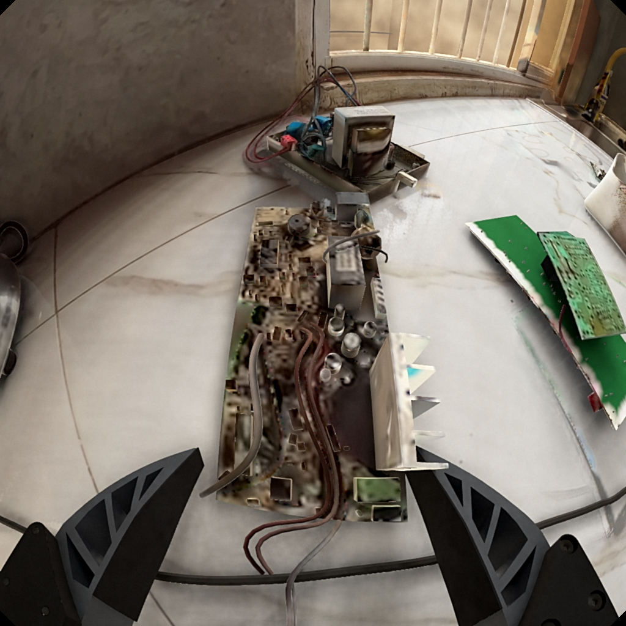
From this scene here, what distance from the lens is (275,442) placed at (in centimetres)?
11.1

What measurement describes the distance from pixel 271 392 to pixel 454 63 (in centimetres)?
57.5

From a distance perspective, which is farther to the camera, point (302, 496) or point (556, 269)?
point (556, 269)

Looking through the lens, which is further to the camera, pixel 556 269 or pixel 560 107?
pixel 560 107

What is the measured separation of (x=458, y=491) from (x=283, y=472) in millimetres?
65

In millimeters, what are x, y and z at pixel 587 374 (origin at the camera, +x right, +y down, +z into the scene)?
(154, 34, 114)

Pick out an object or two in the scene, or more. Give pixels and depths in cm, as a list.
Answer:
- black cord (357, 570): 8.6 cm
- small green circuit board (576, 272): 12.8 cm
- circuit board tray (378, 163): 21.0 cm

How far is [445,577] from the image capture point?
0.195 feet

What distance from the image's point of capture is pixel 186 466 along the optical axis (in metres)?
0.09

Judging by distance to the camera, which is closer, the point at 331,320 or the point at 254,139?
the point at 331,320

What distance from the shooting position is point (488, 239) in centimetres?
17.3

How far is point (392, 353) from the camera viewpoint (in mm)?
92

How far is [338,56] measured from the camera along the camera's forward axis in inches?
10.19

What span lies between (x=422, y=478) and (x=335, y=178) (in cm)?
19.0

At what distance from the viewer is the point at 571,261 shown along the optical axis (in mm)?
132

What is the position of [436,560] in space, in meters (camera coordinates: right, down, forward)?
(0.052, 0.104, 0.086)

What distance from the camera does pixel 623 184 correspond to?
157 mm

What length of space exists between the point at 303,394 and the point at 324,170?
0.528 ft
